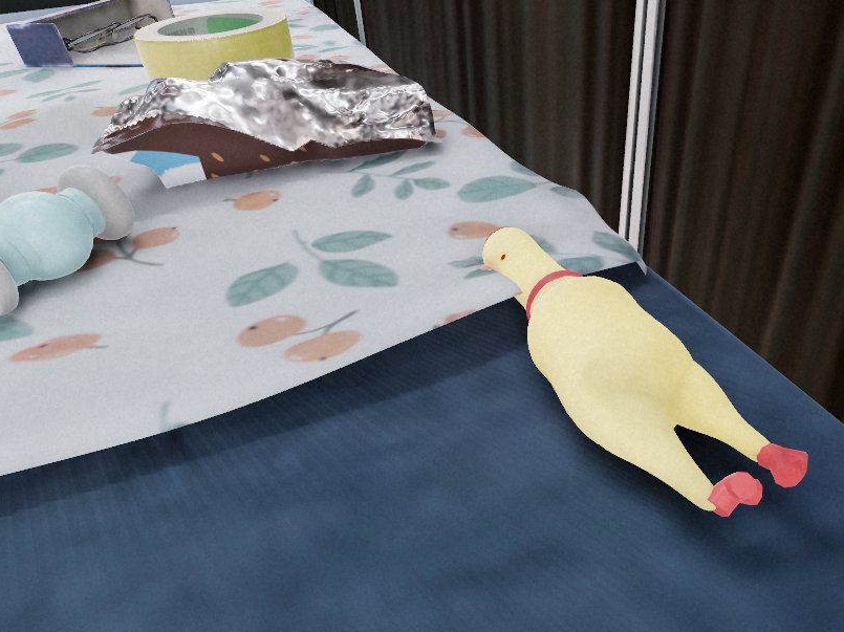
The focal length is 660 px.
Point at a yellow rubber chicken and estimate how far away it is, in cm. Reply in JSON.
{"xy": [610, 402], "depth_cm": 16.5}
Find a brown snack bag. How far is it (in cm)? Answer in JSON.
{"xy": [241, 118], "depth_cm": 33.5}
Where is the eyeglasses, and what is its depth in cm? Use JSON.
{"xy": [114, 36], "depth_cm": 66.1}
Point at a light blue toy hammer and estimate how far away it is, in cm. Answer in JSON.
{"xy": [5, 252], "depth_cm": 24.8}
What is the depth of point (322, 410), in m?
0.20
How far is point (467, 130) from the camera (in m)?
0.38
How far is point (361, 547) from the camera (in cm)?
15.9
